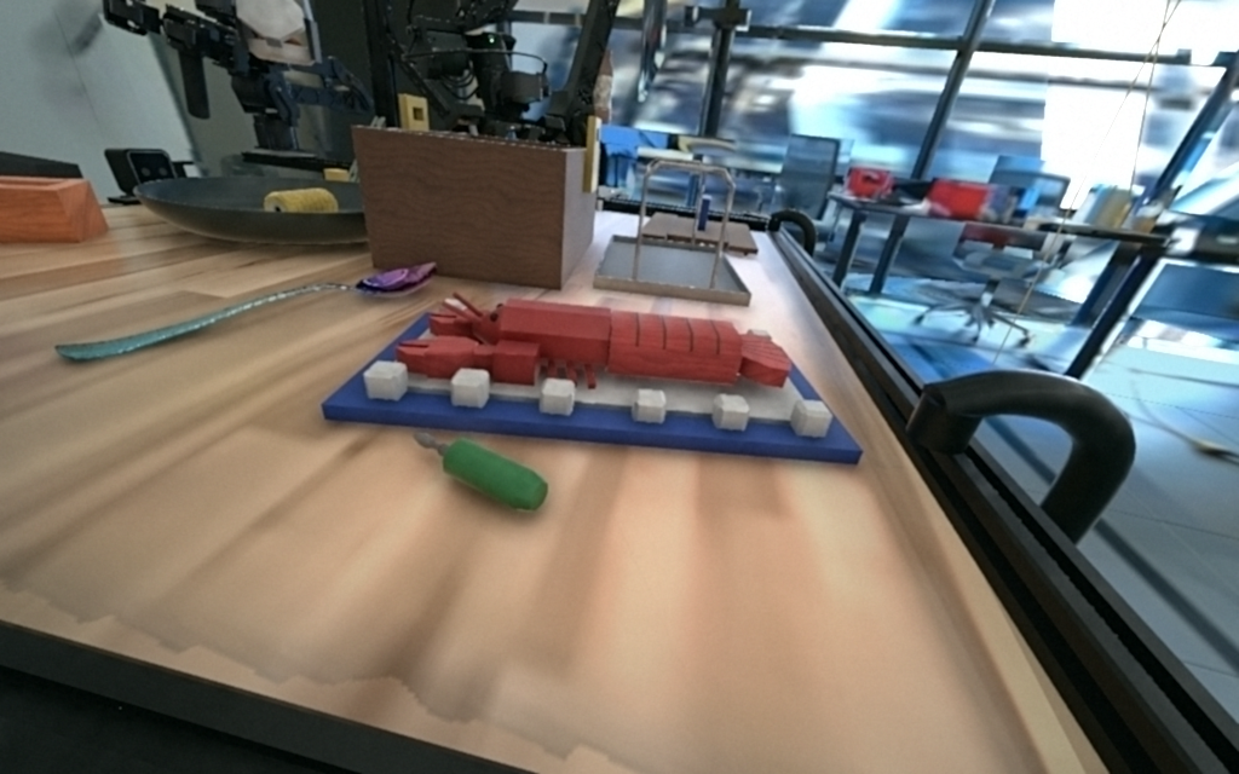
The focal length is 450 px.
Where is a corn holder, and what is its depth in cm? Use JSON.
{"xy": [517, 490], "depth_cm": 14.9}
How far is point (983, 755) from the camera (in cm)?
10.5
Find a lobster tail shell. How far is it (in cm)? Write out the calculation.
Position in the image: (679, 336)
Endpoints: (611, 341), (742, 354)
Size in pixels = √((742 - 611)² + (354 - 341)²) = 132 px
Physical size ≈ 6.3 cm
Distance = focal length × physical size / size in pixels = 450 × 6.3 / 132 = 21.5 cm
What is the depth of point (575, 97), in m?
0.764
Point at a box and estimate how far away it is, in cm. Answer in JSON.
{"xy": [407, 178], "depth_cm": 34.5}
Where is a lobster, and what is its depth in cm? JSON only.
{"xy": [582, 333], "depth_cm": 21.5}
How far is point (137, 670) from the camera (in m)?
0.084
